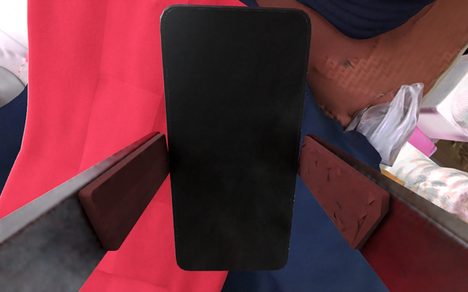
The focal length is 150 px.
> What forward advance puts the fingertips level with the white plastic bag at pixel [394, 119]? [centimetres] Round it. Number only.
16
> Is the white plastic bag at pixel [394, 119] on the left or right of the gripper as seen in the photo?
right
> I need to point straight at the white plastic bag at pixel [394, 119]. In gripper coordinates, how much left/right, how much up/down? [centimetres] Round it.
26 right and 2 down
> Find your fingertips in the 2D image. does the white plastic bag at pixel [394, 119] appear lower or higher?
higher
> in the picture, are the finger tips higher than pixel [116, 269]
yes
